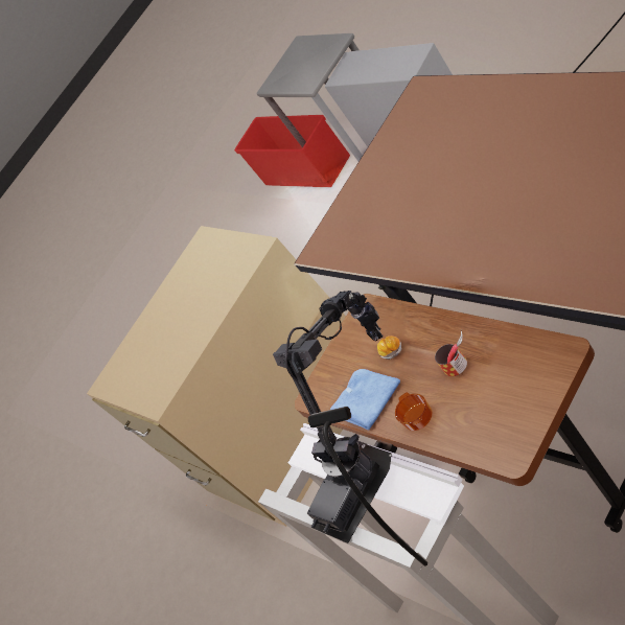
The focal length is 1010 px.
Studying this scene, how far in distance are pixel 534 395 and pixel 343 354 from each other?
59.9 centimetres

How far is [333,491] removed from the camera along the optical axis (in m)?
2.397

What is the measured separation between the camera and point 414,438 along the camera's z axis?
245.4 cm

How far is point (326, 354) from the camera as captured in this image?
2788mm

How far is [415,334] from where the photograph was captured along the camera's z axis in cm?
265.5

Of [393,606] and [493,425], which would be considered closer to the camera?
[493,425]

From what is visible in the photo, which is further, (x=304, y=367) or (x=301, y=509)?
(x=301, y=509)

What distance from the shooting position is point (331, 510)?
2367 millimetres

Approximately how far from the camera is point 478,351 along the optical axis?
2.509 m

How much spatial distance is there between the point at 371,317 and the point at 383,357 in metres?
0.149

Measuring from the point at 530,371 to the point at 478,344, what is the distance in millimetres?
178

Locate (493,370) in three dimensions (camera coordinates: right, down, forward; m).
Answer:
(0.438, 0.140, 2.448)

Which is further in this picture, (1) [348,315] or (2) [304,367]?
(1) [348,315]

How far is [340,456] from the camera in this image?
93.08 inches

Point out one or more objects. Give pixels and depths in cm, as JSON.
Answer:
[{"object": "blue folded towel", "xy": [363, 383], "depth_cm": 263.2}, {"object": "orange bowl", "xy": [410, 407], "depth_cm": 251.1}]

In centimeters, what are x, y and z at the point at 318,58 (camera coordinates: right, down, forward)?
(2.4, -107.0, 426.7)

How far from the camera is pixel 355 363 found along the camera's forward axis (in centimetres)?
271.0

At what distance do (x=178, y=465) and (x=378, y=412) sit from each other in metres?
1.195
